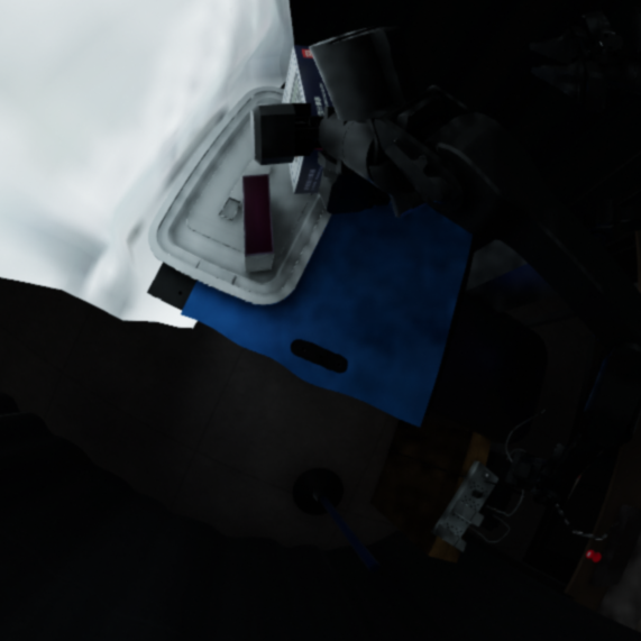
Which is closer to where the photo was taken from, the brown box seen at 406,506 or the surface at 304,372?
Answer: the surface at 304,372
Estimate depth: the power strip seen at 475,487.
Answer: approximately 29.5 inches
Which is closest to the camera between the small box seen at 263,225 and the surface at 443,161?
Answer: the surface at 443,161
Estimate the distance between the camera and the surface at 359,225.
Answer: approximately 20.2 inches
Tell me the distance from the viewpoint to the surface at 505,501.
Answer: approximately 31.0 inches
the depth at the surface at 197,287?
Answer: approximately 17.6 inches
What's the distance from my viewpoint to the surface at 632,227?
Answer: approximately 17.6 inches
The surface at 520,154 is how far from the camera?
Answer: approximately 7.1 inches
